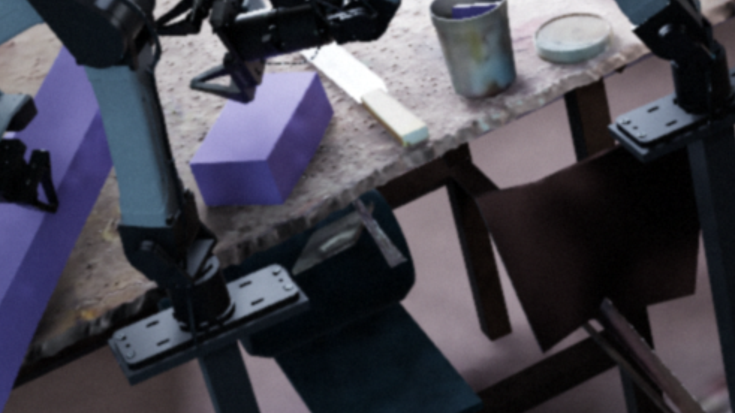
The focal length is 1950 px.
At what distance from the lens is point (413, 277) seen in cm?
291.5

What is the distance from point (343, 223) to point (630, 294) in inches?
19.13

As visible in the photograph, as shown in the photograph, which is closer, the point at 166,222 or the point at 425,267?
the point at 166,222

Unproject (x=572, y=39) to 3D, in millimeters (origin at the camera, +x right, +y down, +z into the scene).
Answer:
(252, -206, 2405)

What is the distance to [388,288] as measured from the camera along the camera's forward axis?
2.884m

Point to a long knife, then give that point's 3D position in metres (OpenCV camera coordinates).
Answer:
[376, 96], at (0.011, -0.135, 2.386)

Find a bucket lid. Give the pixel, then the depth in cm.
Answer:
[581, 32], 241.6 cm

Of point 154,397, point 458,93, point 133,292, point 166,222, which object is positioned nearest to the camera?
point 166,222

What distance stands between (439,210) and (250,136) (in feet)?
5.232

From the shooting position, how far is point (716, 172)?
2255 millimetres

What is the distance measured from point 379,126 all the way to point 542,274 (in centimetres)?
30.5

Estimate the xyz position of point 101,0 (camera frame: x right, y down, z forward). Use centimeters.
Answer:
(-25.7, -19.8, 186.3)

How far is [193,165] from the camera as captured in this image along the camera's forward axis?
7.436 ft

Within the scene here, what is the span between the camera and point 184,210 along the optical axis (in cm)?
202.1

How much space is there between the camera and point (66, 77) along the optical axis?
2303 mm

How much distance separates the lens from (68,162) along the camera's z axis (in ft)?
7.214

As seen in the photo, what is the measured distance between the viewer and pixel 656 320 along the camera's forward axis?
3.454 metres

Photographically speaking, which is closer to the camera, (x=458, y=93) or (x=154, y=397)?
(x=458, y=93)

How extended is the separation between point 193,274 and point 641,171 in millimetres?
714
